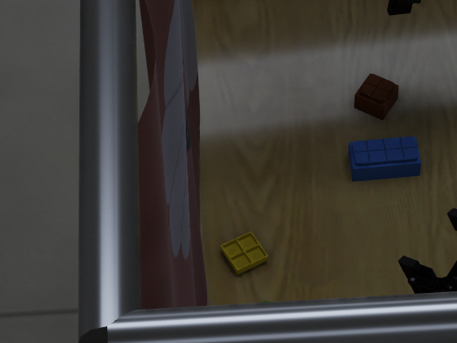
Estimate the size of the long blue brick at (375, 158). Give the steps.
Real size ~ 6.5 cm
Edges: (349, 161), (419, 155)
Size in the image = sqrt((419 - 349)**2 + (161 - 155)**2) = 70 px
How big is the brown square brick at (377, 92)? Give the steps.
Real size ~ 3.7 cm
Edges: (368, 113), (385, 78)
Size in the image = sqrt((385 - 368)**2 + (113 - 78)**2) = 39 px
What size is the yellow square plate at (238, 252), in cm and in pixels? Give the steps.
Real size ~ 3.3 cm
Edges: (228, 260), (260, 244)
Size in the image = sqrt((260 - 228)**2 + (260 - 244)**2) = 36 px
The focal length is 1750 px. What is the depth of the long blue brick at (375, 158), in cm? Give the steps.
Distance from the camera = focal length * real size / size in the image = 1750 * 6.5 / 70 = 162.5 cm
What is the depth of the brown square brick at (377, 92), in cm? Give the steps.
Distance from the camera = focal length * real size / size in the image = 1750 * 3.7 / 39 = 166.0 cm
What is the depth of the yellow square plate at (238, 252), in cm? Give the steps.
Distance from the camera = focal length * real size / size in the image = 1750 * 3.3 / 36 = 160.4 cm
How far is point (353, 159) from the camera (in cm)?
161.6
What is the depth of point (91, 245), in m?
0.50
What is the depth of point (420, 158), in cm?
161.8
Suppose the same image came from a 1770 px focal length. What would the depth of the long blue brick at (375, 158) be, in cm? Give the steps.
Distance from the camera = focal length * real size / size in the image = 1770 * 6.5 / 70 = 164.4 cm
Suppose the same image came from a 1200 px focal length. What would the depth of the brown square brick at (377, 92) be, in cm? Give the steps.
Distance from the camera = focal length * real size / size in the image = 1200 * 3.7 / 39 = 113.8 cm
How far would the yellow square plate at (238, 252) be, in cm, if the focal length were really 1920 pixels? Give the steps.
Distance from the camera = focal length * real size / size in the image = 1920 * 3.3 / 36 = 176.0 cm
